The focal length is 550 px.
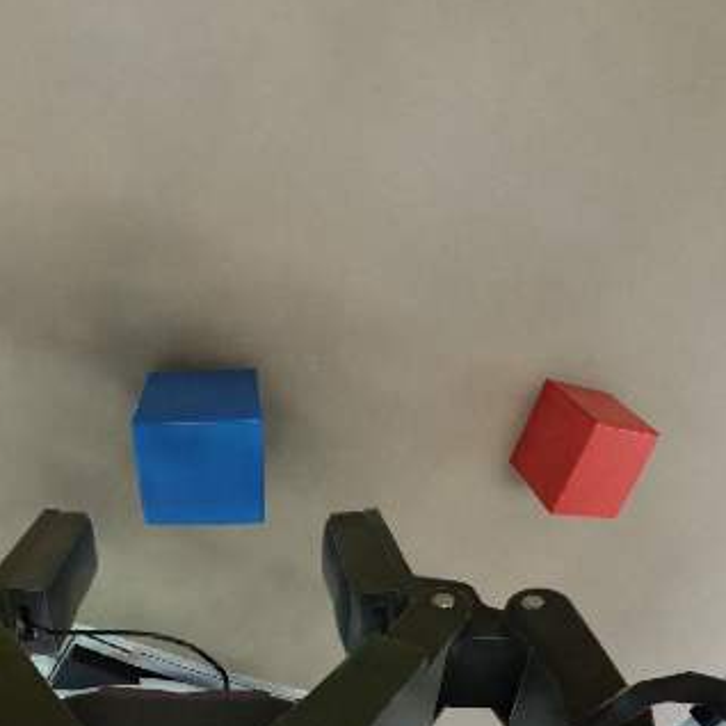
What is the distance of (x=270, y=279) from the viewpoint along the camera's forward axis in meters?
0.22

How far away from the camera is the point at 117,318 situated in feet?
0.70

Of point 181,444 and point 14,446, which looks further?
point 14,446

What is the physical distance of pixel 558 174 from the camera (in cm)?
23.7

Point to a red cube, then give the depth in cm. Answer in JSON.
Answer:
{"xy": [590, 476], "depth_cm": 24.4}

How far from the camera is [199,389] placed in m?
0.21

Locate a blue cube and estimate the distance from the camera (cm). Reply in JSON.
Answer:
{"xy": [183, 412], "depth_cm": 19.3}

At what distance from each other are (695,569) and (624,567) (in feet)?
0.34

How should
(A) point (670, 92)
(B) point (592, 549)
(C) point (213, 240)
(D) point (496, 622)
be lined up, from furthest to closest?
(B) point (592, 549)
(A) point (670, 92)
(C) point (213, 240)
(D) point (496, 622)

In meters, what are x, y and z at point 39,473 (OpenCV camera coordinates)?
(-0.156, 0.059, 0.234)

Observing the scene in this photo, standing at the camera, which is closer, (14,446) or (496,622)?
(496,622)

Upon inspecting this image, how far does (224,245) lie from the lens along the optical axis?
214 mm

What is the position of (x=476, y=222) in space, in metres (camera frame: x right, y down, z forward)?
(0.052, -0.060, 0.236)

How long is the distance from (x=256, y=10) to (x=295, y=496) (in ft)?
0.73

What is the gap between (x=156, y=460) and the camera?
0.626 ft

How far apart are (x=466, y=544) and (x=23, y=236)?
0.929ft

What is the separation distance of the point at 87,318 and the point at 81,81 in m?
0.10

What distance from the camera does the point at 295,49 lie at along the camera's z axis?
0.19 m

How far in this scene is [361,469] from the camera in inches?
10.68
